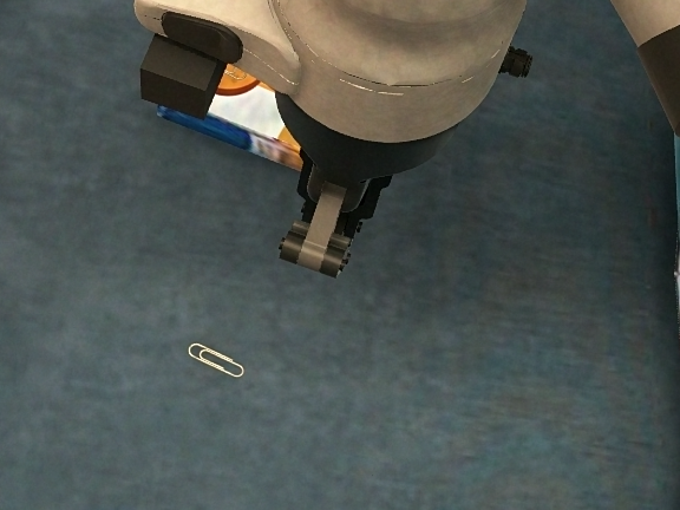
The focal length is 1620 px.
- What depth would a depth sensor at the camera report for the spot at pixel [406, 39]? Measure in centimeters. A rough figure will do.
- 51 centimeters
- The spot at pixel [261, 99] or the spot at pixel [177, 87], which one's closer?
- the spot at pixel [177, 87]
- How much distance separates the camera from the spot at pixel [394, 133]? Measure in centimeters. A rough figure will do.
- 57 centimeters
